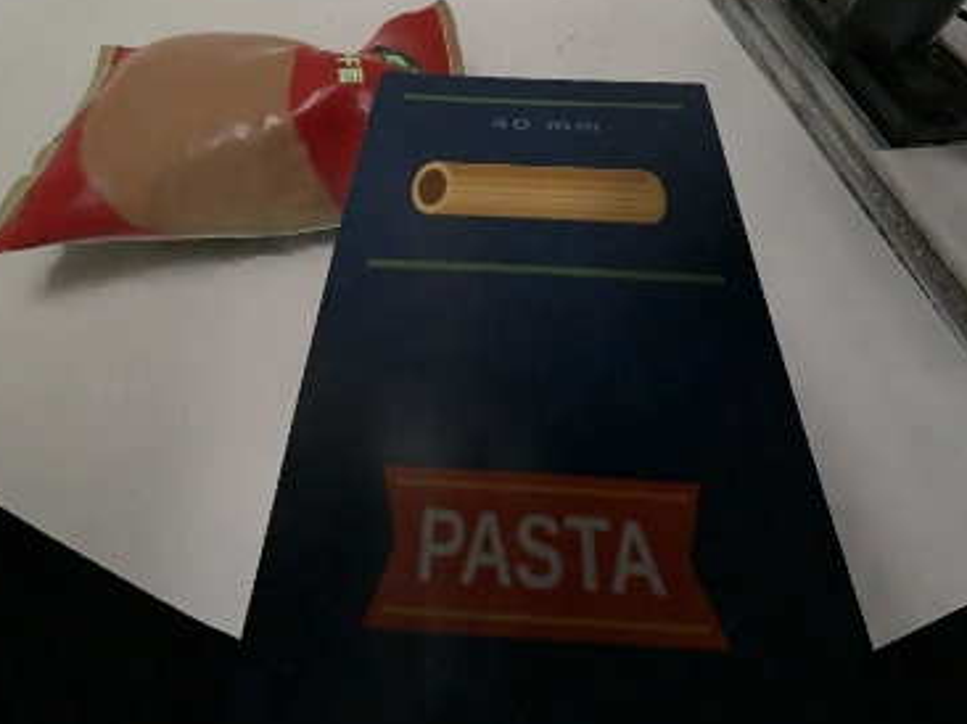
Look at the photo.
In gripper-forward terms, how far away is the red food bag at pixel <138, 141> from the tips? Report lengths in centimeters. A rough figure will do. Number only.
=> 14
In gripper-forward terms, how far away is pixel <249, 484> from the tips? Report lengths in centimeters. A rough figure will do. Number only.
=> 12
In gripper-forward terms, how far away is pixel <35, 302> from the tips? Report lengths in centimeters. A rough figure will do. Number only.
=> 16
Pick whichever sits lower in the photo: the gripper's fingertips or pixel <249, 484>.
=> The gripper's fingertips
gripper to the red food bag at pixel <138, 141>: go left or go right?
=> left
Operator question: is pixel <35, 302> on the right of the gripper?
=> No
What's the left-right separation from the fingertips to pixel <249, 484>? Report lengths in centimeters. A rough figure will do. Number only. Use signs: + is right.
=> -11
